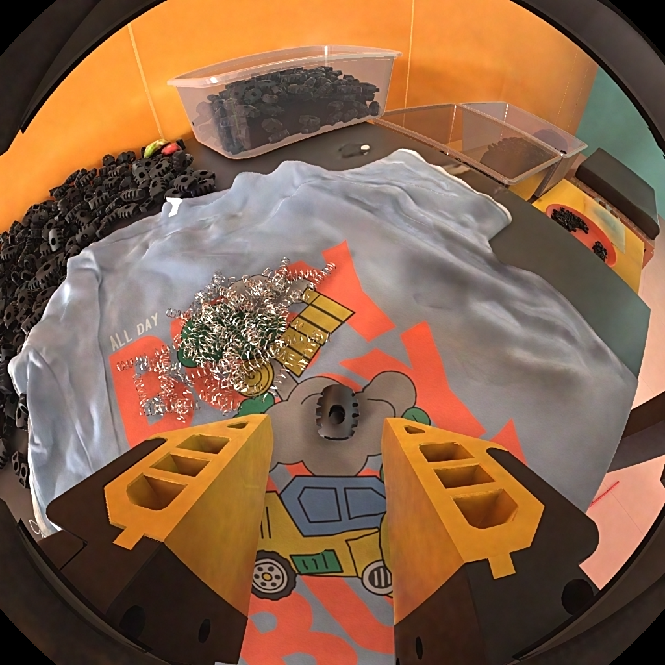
(1) Along the line the hand is pointing, how far ahead of the fingertips does point (412, 306) lie? Use a full sentence.
Solution: For the fingertips to be even with point (412, 306), the arm must advance 66 mm.
(2) How far is the clear plastic bin at (225, 103) from the fingertips, broken down into sideways, up-down and forward-back? Use a full sentence.
Solution: Seen from the gripper's frame, the fingertips reach the clear plastic bin at (225, 103) by moving 88 mm left, 156 mm up and 170 mm forward.
(3) would 30 mm of forward travel leave the gripper short of the dark grey housing at (330, 401)
Solution: no
(4) up/down in my cam frame to face point (252, 302)
Use a full sentence.
Solution: To point straight at point (252, 302), the robot's hand shifts in its camera picture up.
(5) Point (373, 251) sits on which side of the fingers, left or right? Use a full sentence.
Solution: To line up with point (373, 251), the gripper must shift right.
(6) Left or right: where is point (412, 306) relative to the jaws? Use a full sentence.
Solution: With respect to the fingers, point (412, 306) is located on the right.
(7) Is the dark grey housing at (330, 401) left or right of the gripper, and by how much? Use a full sentence.
Solution: The off-center distance of the dark grey housing at (330, 401) from the gripper centerline is 1 mm right.
